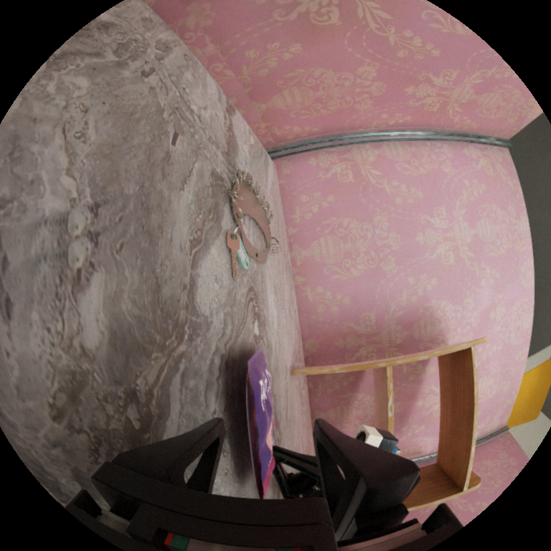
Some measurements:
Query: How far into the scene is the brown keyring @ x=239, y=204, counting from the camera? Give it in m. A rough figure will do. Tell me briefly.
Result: The brown keyring @ x=239, y=204 is at a depth of 0.27 metres.
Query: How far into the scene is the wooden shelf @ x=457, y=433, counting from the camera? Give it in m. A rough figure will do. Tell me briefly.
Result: The wooden shelf @ x=457, y=433 is at a depth of 0.30 metres.
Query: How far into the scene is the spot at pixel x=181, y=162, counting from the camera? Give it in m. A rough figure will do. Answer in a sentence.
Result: The spot at pixel x=181, y=162 is at a depth of 0.16 metres.
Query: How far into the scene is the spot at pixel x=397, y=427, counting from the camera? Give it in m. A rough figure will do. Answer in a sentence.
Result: The spot at pixel x=397, y=427 is at a depth of 0.55 metres.
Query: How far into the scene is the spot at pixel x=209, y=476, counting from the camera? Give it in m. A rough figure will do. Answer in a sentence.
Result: The spot at pixel x=209, y=476 is at a depth of 0.07 metres.
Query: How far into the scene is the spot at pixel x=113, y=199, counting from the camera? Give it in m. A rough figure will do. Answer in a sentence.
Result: The spot at pixel x=113, y=199 is at a depth of 0.09 metres.
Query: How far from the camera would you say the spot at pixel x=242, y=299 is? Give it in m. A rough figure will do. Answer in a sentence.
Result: The estimated depth of the spot at pixel x=242, y=299 from the camera is 0.25 metres.
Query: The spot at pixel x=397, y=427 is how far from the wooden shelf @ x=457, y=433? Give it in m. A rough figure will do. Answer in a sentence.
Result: The spot at pixel x=397, y=427 lies at a distance from the wooden shelf @ x=457, y=433 of about 0.30 metres.
